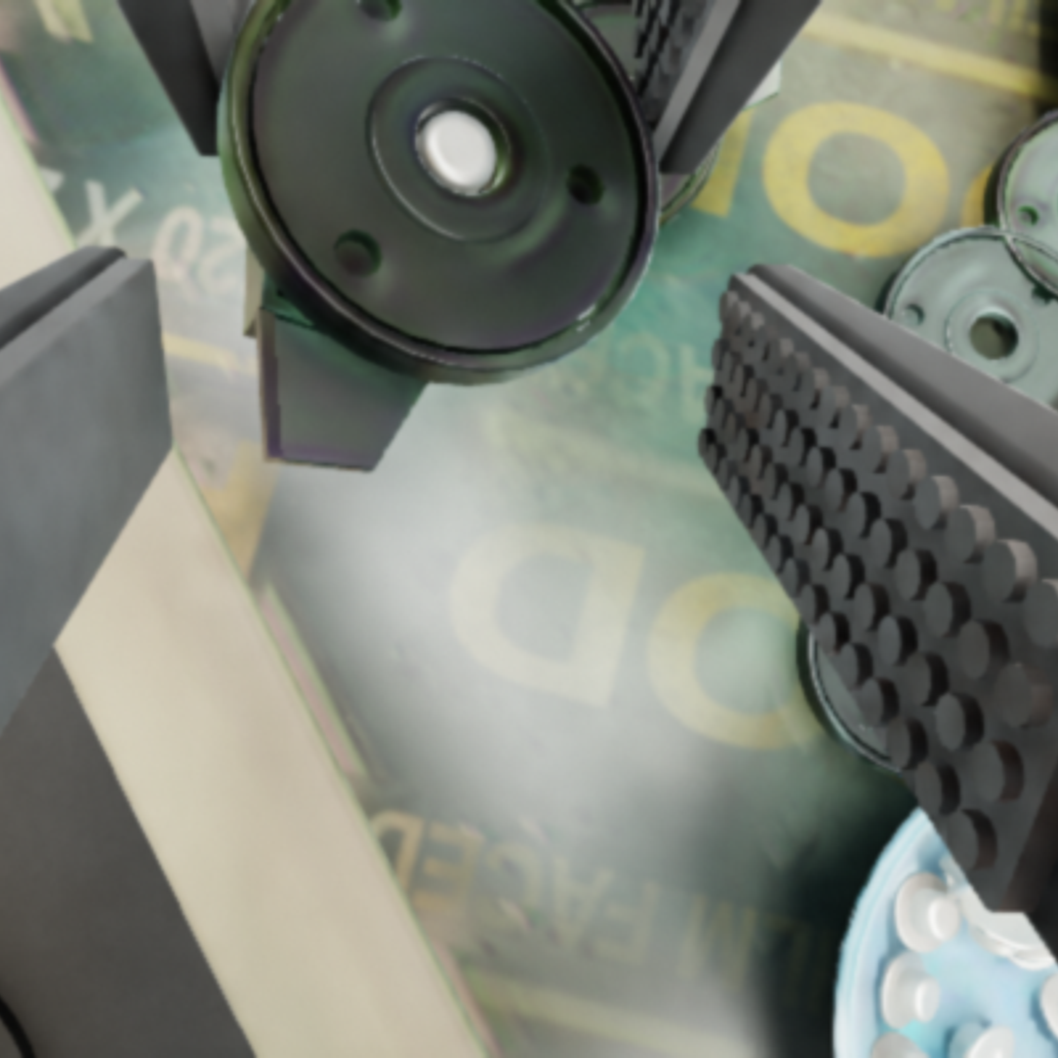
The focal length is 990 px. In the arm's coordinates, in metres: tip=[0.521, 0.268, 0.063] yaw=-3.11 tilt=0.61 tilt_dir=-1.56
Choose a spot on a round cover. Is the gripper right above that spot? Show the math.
Round cover: pixel (1038, 207)
Spot straight below the gripper: (423, 480)
Error right in the picture ≈ 0.119 m
Error up in the picture ≈ 0.055 m
Picture right, in the arm's axes = (cos(yaw), sin(yaw)) = (cos(-3.11), sin(-3.11)) = (-1.000, -0.032)
Picture up, in the arm's axes = (-sin(yaw), cos(yaw)) = (0.032, -1.000)
Move = error right × picture right + error up × picture up = 0.119 × (-1.000, -0.032) + 0.055 × (0.032, -1.000) = (-0.117, -0.059) m
Target = tip + move = (0.521, 0.268) + (-0.117, -0.059) = (0.404, 0.209) m
Length of the move = √((-0.117)² + (-0.059)²) = 0.131 m
Lined up (within 0.02 m)? 0.131 ≥ 0.02, so no
